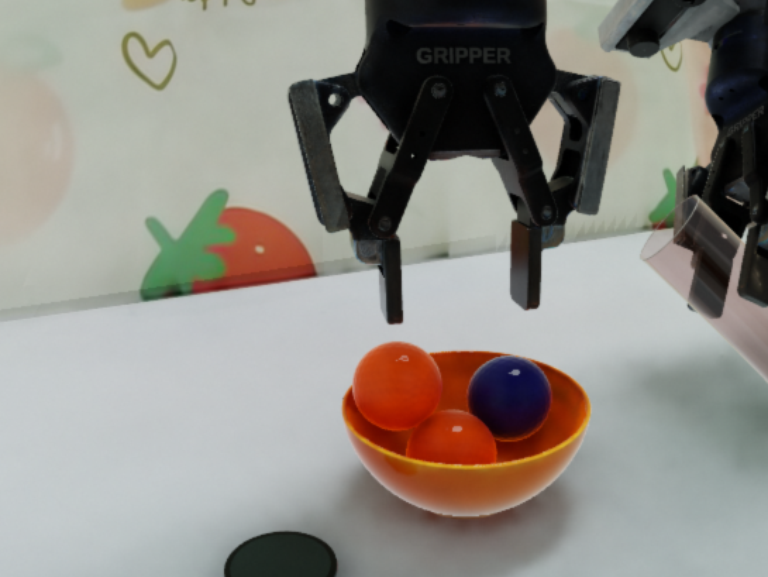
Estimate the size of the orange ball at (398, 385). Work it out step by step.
True size ≈ 4.2 cm
Edge pixels: (352, 385), (442, 385)
Size in pixels = 442 - 352 = 90 px
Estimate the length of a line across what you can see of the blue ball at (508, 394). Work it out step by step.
True size ≈ 4.2 cm
Edge pixels: (480, 366), (541, 427)
Size in pixels = sqrt((541 - 480)^2 + (427 - 366)^2) = 86 px
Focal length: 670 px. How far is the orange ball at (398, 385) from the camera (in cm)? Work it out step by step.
Distance from the camera = focal length * true size / size in pixels = 670 * 4.2 / 90 = 31.3 cm
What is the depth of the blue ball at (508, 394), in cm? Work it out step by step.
Distance from the camera = focal length * true size / size in pixels = 670 * 4.2 / 86 = 32.7 cm
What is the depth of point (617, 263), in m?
0.694
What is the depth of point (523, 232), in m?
0.285
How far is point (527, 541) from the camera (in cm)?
27.6
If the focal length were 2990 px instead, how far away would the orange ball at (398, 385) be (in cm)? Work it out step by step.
Distance from the camera = focal length * true size / size in pixels = 2990 * 4.2 / 90 = 139.5 cm
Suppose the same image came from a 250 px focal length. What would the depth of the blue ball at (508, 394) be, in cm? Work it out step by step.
Distance from the camera = focal length * true size / size in pixels = 250 * 4.2 / 86 = 12.2 cm
